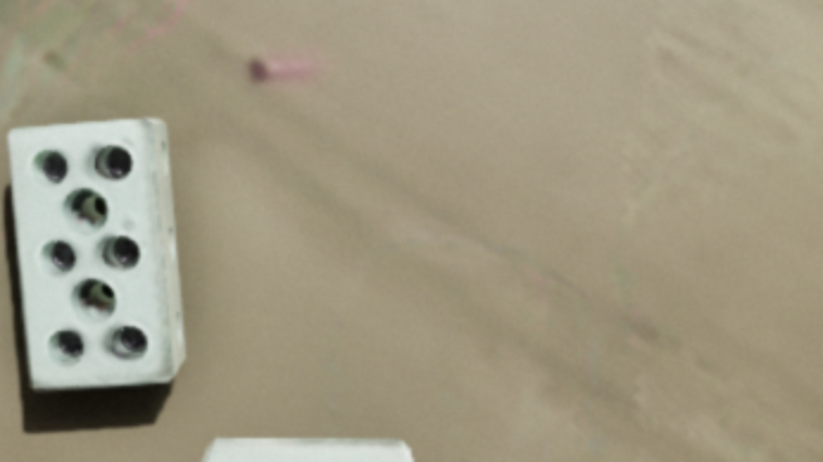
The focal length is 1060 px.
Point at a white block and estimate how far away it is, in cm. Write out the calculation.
Location: (148, 308)
Endpoints: (86, 123), (108, 387)
Apparent span = sqrt((108 - 86)^2 + (387 - 123)^2) = 265 px
True span: about 3.7 cm
Distance = focal length * true span / apparent span = 1060 * 3.7 / 265 = 14.8 cm
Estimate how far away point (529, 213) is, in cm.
16.1
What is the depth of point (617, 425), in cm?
16.3
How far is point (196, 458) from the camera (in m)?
0.164
